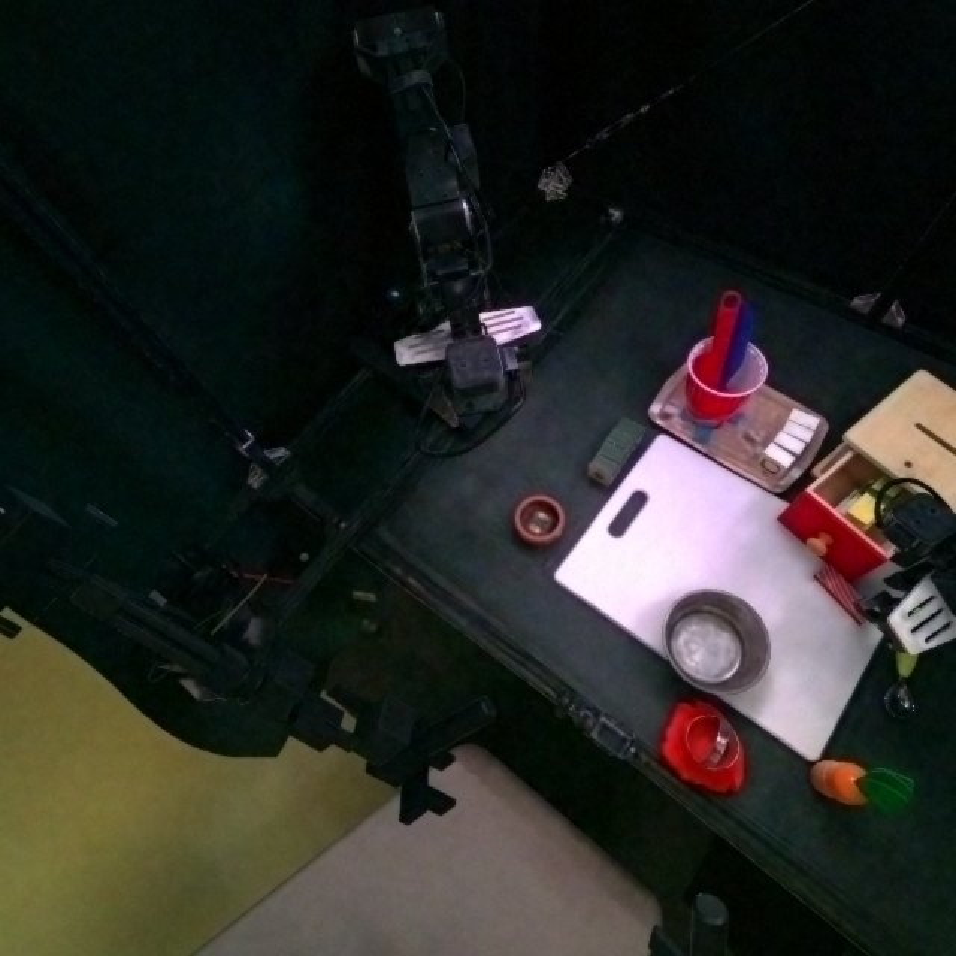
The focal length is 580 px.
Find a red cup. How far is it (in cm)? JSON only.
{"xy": [710, 405], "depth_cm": 78.4}
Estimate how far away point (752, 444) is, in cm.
83.4
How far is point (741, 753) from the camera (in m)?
0.659
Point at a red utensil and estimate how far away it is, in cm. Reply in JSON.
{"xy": [714, 362], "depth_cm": 78.9}
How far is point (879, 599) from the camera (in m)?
0.617
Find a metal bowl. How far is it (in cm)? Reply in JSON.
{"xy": [720, 643], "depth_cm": 71.6}
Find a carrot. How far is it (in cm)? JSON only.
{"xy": [876, 783], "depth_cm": 55.4}
